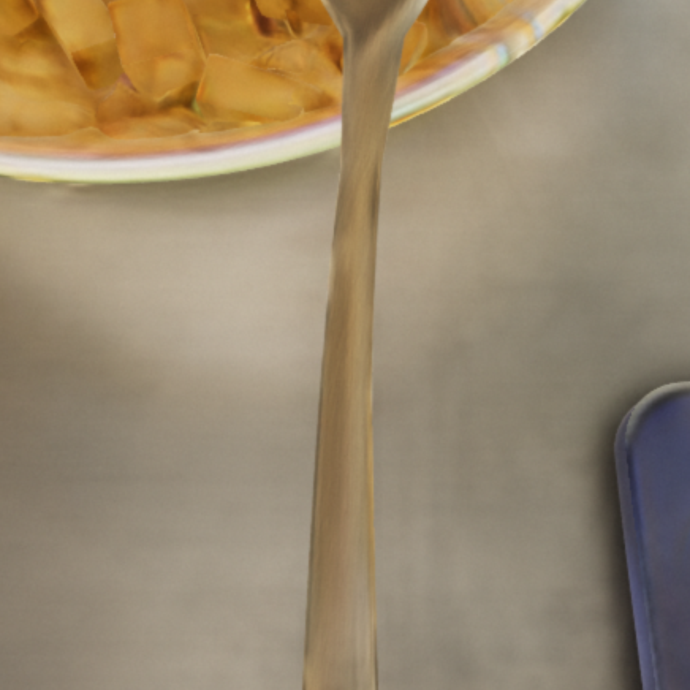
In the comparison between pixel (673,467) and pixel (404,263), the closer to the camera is pixel (673,467).
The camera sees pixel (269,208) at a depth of 18.5 centimetres.
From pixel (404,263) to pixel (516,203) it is 3.5 centimetres.
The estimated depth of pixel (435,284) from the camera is 17.3 centimetres.
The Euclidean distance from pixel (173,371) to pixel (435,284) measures 7.0 centimetres.
